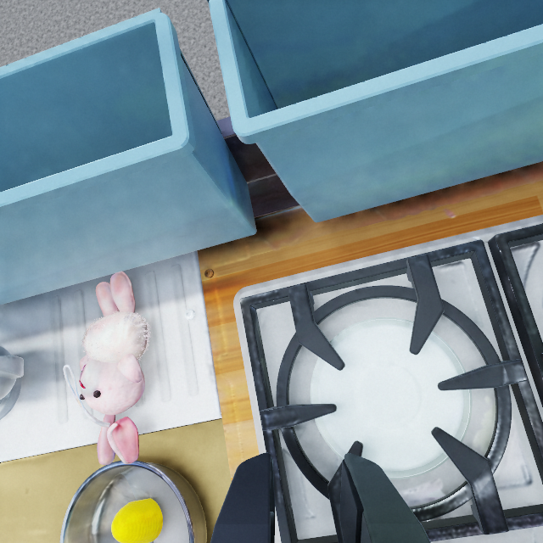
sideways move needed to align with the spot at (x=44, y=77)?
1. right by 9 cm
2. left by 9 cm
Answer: 2. left by 9 cm
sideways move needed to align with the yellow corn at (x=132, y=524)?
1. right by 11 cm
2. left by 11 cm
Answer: 2. left by 11 cm
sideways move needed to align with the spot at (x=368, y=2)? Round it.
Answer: Right by 2 cm
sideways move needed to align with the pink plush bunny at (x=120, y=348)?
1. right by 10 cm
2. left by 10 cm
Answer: 2. left by 10 cm
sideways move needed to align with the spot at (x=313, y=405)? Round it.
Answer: Right by 1 cm
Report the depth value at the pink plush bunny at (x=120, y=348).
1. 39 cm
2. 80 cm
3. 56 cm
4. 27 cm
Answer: 4. 27 cm
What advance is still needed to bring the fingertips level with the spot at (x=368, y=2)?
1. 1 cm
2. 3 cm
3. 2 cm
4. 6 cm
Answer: 2. 3 cm
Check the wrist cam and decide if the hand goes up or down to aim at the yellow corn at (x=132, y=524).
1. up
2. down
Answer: 2. down
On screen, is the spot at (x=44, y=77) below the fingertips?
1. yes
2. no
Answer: 2. no
